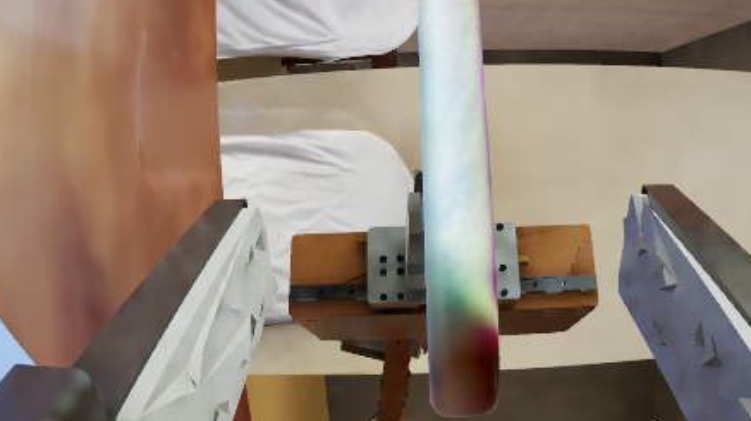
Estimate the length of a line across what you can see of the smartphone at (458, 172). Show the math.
Real size ≈ 1.0 cm
Edges: (422, 174), (489, 172)
Size in pixels = √((489 − 422)² + (174 − 172)²) = 67 px
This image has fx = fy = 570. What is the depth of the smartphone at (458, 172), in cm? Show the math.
Depth = focal length × real size / size in pixels = 570 × 1.0 / 67 = 8.5 cm
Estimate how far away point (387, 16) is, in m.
1.243
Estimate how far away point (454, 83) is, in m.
0.088
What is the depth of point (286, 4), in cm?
119.9
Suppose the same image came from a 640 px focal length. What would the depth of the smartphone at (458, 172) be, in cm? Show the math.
Depth = focal length × real size / size in pixels = 640 × 1.0 / 67 = 9.6 cm
